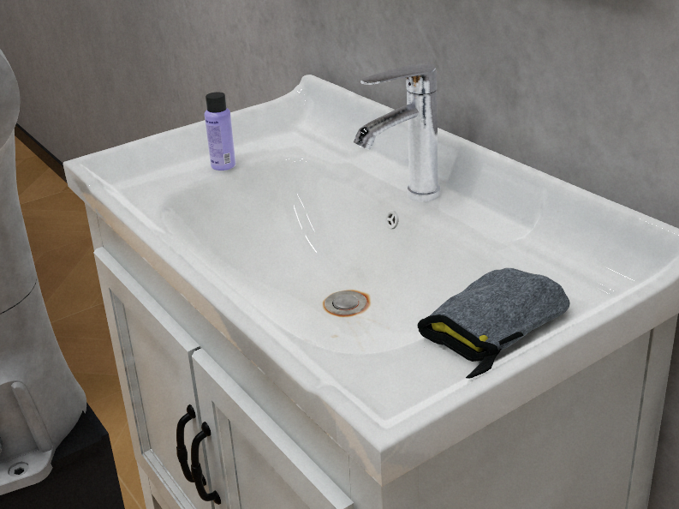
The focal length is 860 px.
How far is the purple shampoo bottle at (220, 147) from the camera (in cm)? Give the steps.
Actual size: about 9.4 cm
Opposite edges: (217, 113), (223, 170)
Size in pixels = sqrt((223 - 217)^2 + (170 - 113)^2) = 57 px
Distance = focal length * actual size / size in pixels = 860 * 9.4 / 57 = 141.8 cm
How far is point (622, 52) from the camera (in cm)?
98.4
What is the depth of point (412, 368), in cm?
89.3
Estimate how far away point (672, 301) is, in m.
0.953
